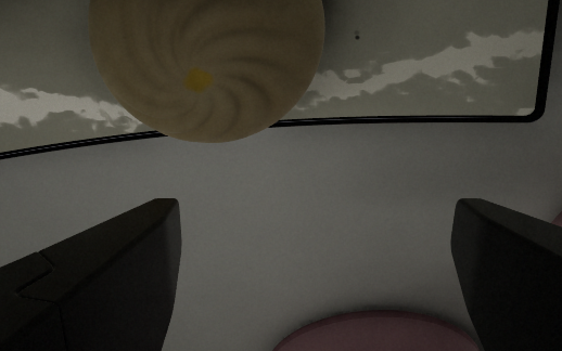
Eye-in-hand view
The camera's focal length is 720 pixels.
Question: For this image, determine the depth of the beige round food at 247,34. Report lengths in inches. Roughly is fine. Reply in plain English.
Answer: The camera is separated from the beige round food at 247,34 by 6 in.

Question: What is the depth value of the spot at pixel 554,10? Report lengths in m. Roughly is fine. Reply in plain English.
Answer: The distance from the camera to the spot at pixel 554,10 is 0.19 m.

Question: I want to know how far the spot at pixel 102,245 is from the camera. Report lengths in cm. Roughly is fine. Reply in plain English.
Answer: The spot at pixel 102,245 sits 9 cm from the camera.

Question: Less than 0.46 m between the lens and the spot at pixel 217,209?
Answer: yes

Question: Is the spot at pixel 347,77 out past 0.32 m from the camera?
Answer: no

